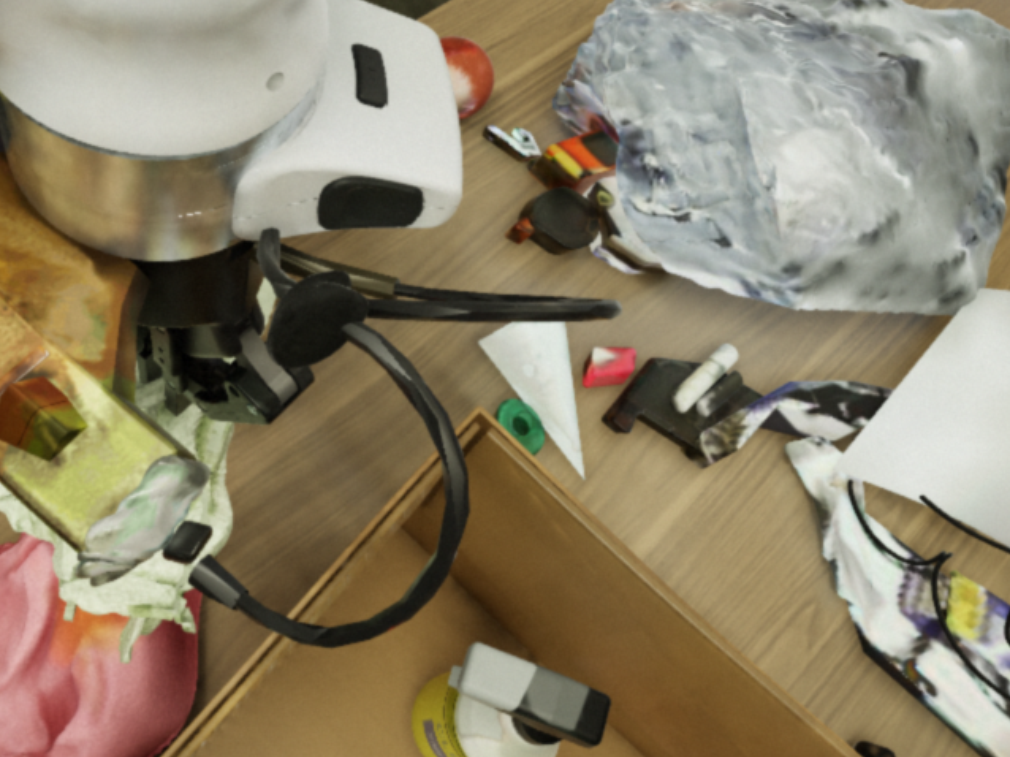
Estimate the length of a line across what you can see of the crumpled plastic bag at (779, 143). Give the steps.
Physical size: about 47.8 cm
Edges: (555, 111), (1006, 176)
Size in the image = sqrt((1006 - 555)^2 + (176 - 111)^2) = 456 px
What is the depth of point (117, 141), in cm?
20.7
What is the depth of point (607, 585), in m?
0.541
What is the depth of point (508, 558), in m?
0.617
